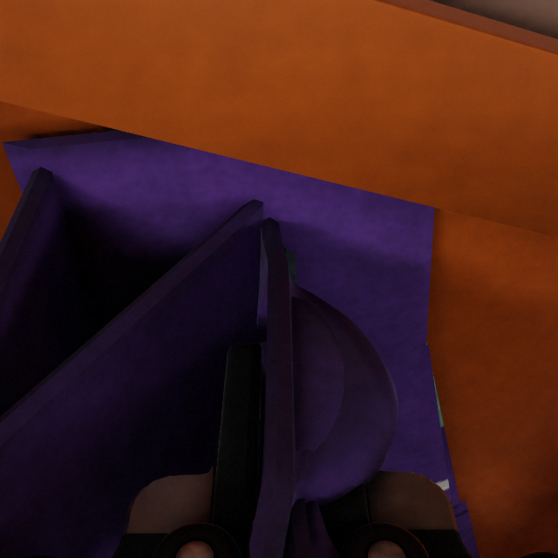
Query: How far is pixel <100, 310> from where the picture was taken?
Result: It's about 0.15m away.
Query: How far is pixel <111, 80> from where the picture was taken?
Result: It's about 0.07m away.
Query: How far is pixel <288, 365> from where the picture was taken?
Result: It's about 0.10m away.
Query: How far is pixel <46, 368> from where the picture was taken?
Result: It's about 0.12m away.
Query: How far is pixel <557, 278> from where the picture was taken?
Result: It's about 0.16m away.
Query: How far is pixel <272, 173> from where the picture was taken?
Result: It's about 0.13m away.
